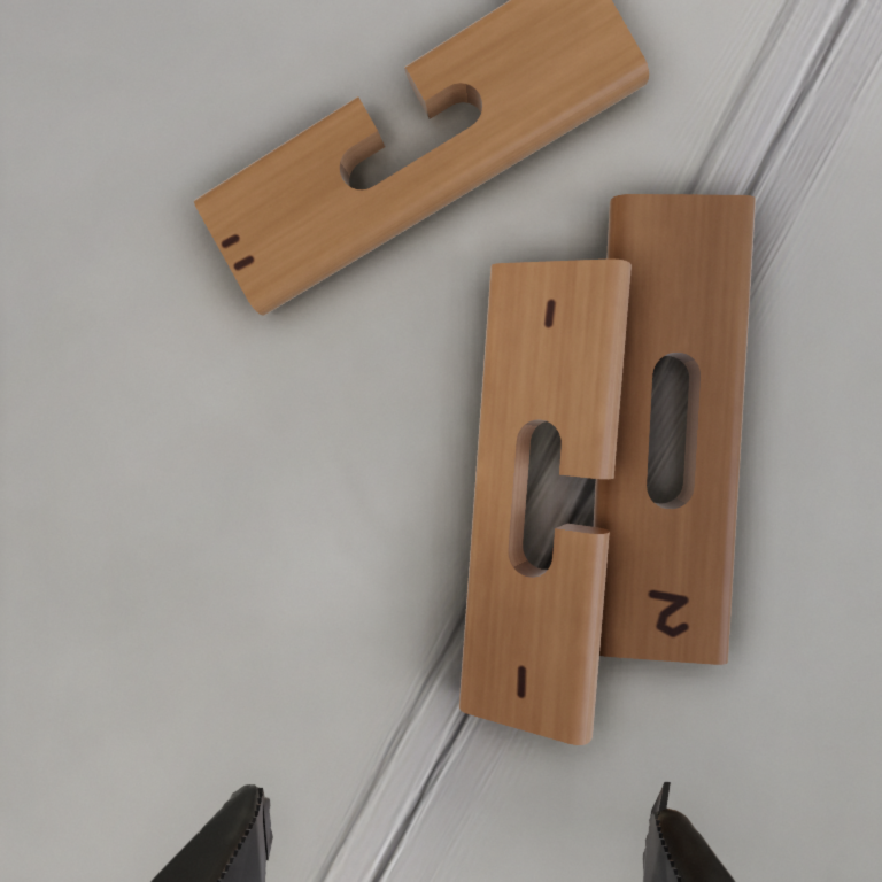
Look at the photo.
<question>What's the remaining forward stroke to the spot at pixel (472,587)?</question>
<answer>5.1 cm</answer>
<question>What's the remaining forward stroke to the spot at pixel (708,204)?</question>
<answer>7.7 cm</answer>
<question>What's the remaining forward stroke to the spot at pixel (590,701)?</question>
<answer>3.7 cm</answer>
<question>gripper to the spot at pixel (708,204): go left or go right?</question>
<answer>Right</answer>
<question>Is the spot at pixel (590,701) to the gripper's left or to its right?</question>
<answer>Right</answer>
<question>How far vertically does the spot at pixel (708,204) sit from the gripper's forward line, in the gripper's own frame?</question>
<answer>Up 7.6 cm</answer>
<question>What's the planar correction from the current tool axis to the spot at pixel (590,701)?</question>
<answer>Right 2.4 cm; down 1.1 cm</answer>
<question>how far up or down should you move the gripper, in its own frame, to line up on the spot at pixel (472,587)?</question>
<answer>Up 0.4 cm</answer>
